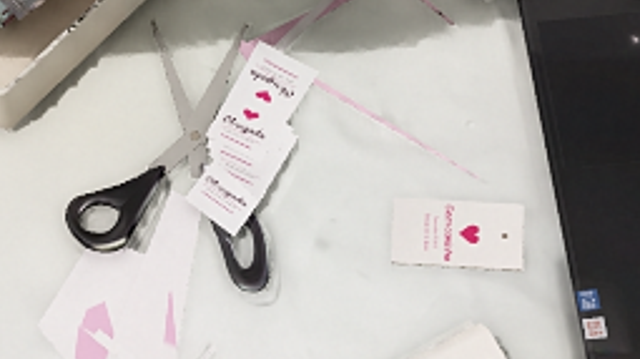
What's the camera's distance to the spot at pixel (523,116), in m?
About 1.70 m from the camera.

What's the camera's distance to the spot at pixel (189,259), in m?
About 1.64 m from the camera.

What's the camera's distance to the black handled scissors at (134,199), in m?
About 1.65 m from the camera.

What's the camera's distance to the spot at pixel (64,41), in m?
About 1.65 m from the camera.

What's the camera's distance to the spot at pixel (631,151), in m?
About 1.68 m from the camera.

